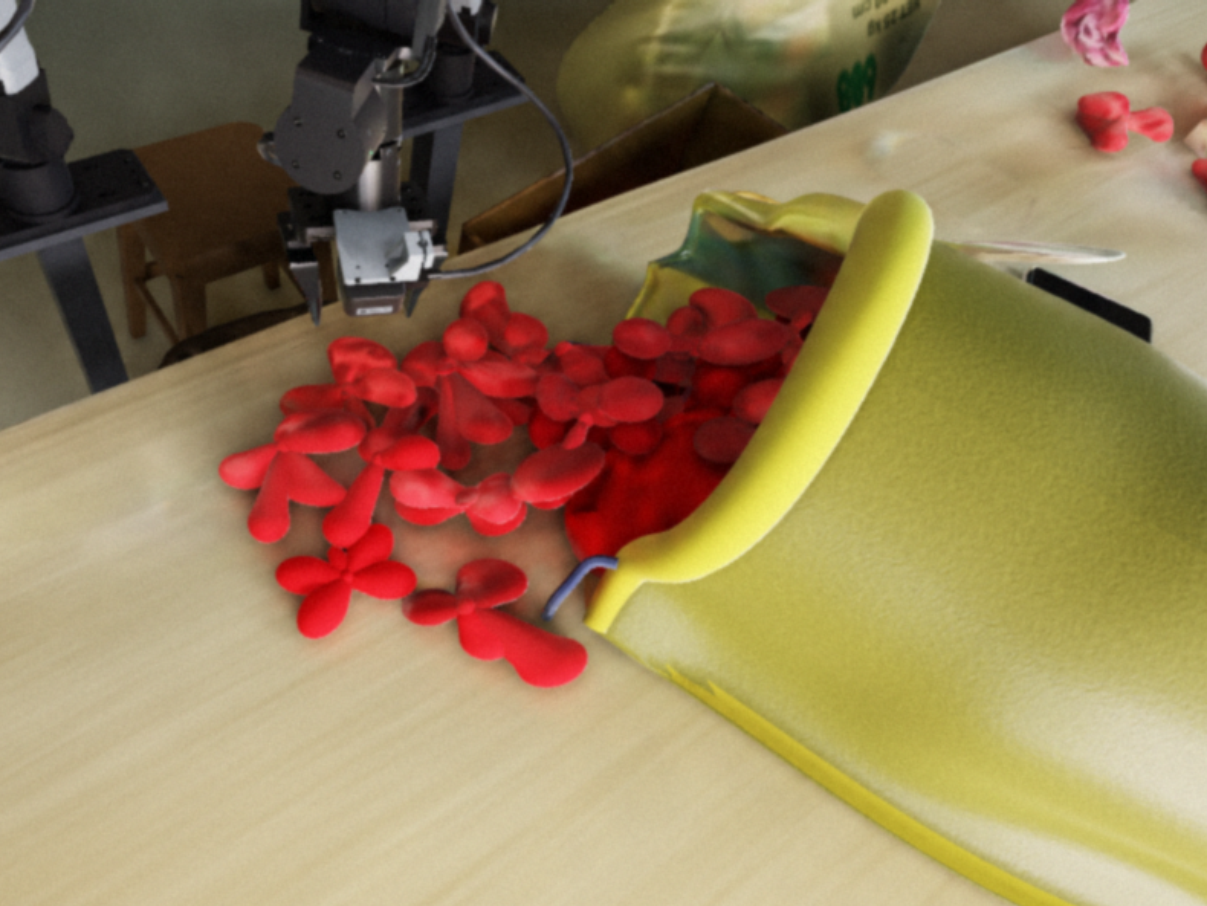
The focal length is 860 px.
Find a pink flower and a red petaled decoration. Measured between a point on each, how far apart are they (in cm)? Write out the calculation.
Pink flower: pixel (1090, 22), depth ≈ 128.9 cm
Red petaled decoration: pixel (326, 433), depth ≈ 72.0 cm
Gap across the image ≈ 121.5 cm
Depth gap = 128.9 − 72.0 = 56.9 cm
Total distance = √(gap across the image² + depth gap²) = √(121.5² + 56.9²) = 134.2 cm
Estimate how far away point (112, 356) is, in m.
1.01
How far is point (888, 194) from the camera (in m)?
0.64
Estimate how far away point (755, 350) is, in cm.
70.5
